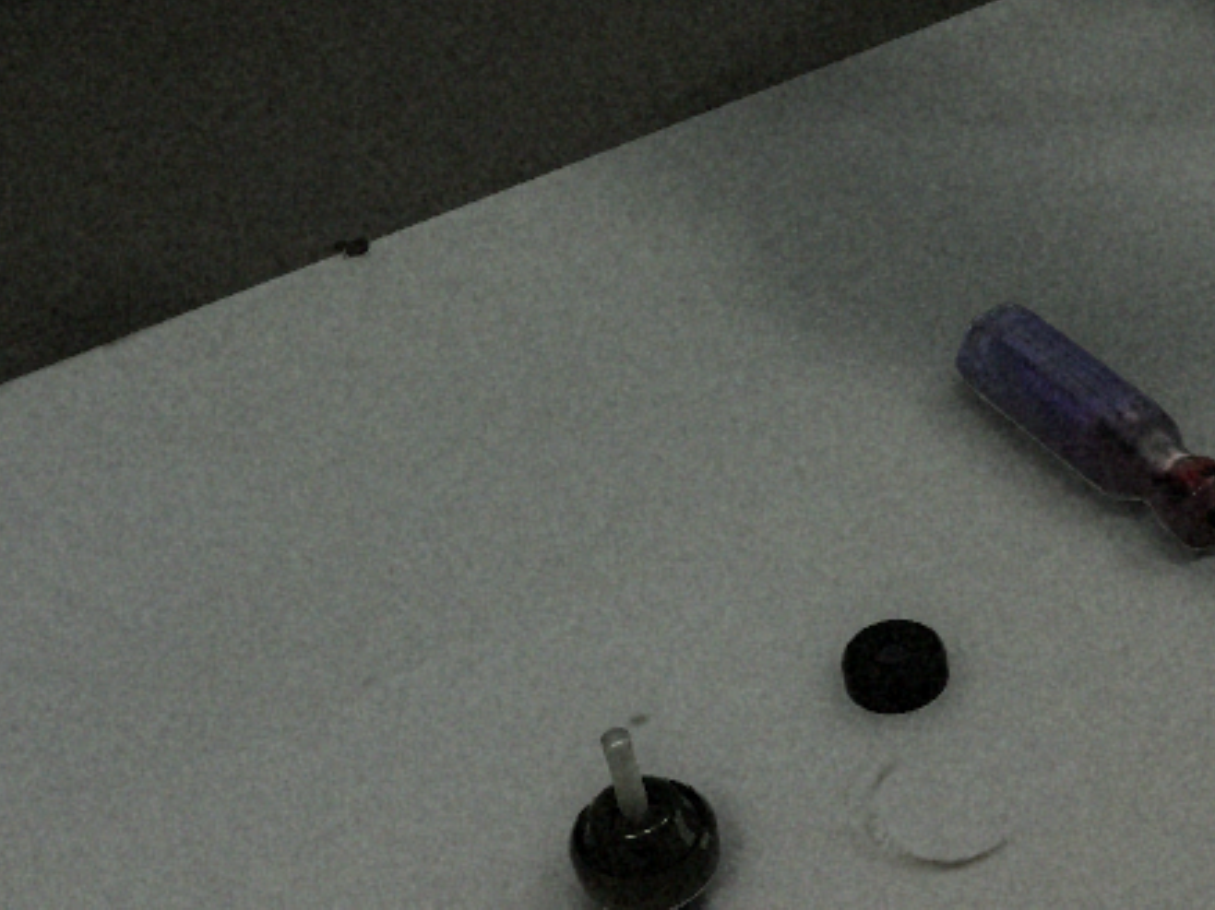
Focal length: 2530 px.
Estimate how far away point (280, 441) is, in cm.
59.0
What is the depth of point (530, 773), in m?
0.488
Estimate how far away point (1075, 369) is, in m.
0.525
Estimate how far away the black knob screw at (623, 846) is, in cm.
46.2
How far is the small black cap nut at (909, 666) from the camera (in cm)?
47.7
